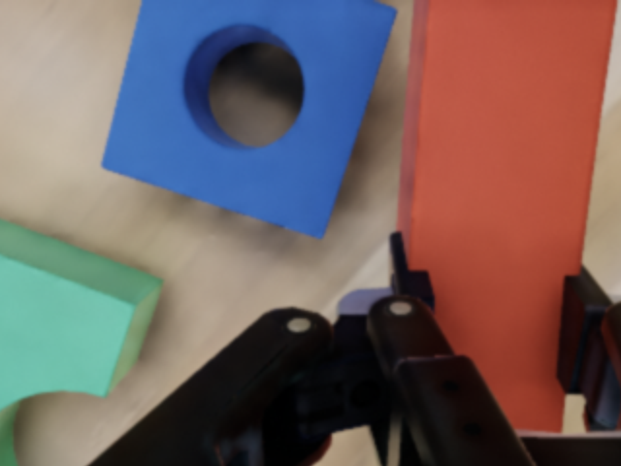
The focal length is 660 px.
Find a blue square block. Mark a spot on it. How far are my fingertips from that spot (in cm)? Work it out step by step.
Where the fingertips would meet: at (472, 267), depth ≈ 16.5 cm
Blue square block: at (175, 70), depth ≈ 20.4 cm
Ahead = object depth − fingertip depth = 20.4 − 16.5 = 3.9 cm
Right of the fingertips ≈ -8.4 cm
Down from the fingertips ≈ -6.2 cm
Total distance = √(ahead² + right² + down²) = √(3.9² + (-8.4)² + (-6.2)²) = 11.1 cm
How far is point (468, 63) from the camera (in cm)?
13.0
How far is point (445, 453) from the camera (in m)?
0.08
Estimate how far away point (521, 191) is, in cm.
13.5
